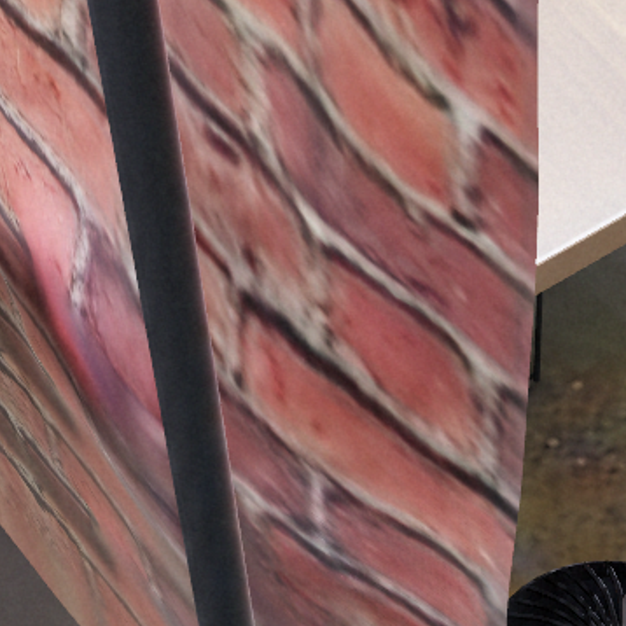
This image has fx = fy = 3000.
more distant of the point at x=34, y=201 / the point at x=170, y=436 ... The point at x=34, y=201.
range to the point at x=128, y=434 ... 4.8 ft.
depth at the point at x=299, y=126 ... 4.0 ft.
closest to lens, the point at x=191, y=549 or the point at x=327, y=530 ... The point at x=191, y=549.
sensor-to-point at x=401, y=619 distance ... 4.6 ft.
